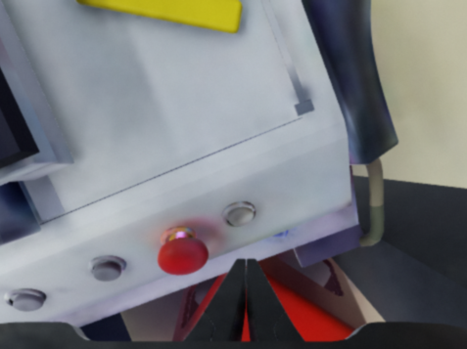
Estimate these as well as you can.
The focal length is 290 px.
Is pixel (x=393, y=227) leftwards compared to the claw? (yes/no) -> no
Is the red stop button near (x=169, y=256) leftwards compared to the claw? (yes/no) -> yes
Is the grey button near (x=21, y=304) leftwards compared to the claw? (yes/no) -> yes
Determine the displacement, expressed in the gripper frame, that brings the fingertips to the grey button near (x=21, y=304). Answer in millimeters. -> Using the gripper's own axes, the move from the fingertips to the grey button near (x=21, y=304) is 131 millimeters to the left, 47 millimeters down and 18 millimeters forward.
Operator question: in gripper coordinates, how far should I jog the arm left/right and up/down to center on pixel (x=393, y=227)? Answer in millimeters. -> To line the gripper up with pixel (x=393, y=227) in its own frame, it should move 157 millimeters to the right and 97 millimeters down.
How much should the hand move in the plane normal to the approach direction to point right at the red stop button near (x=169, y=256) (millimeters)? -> Shift 40 millimeters to the left and 11 millimeters down.
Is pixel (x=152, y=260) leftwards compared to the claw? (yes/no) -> yes
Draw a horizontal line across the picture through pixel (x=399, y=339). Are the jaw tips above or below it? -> In the picture, the jaw tips are above pixel (x=399, y=339).
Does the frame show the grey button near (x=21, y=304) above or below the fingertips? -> In the frame, the grey button near (x=21, y=304) is below the fingertips.
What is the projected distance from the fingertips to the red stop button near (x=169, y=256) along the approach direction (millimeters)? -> It's 19 millimeters.
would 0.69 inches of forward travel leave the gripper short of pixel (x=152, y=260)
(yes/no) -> yes
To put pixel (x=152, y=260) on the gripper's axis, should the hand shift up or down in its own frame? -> For pointing at pixel (x=152, y=260), the required vertical shift in gripper coordinates is down.
